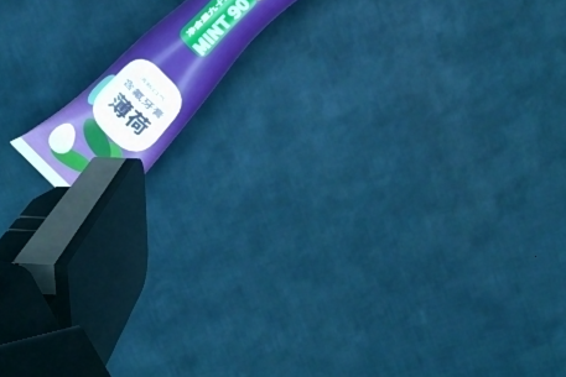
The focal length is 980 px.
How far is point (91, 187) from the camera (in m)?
0.136
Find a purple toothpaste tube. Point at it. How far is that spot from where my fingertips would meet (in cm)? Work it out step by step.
Where the fingertips would meet: at (375, 221), depth ≈ 15.3 cm
Purple toothpaste tube: at (117, 100), depth ≈ 37.7 cm
Ahead = object depth - fingertip depth = 37.7 - 15.3 = 22.4 cm
Right of the fingertips ≈ -8.7 cm
Down from the fingertips ≈ -2.1 cm
Total distance = √(ahead² + right² + down²) = √(22.4² + (-8.7)² + (-2.1)²) = 24.1 cm
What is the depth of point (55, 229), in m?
0.124
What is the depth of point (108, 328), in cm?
13.4
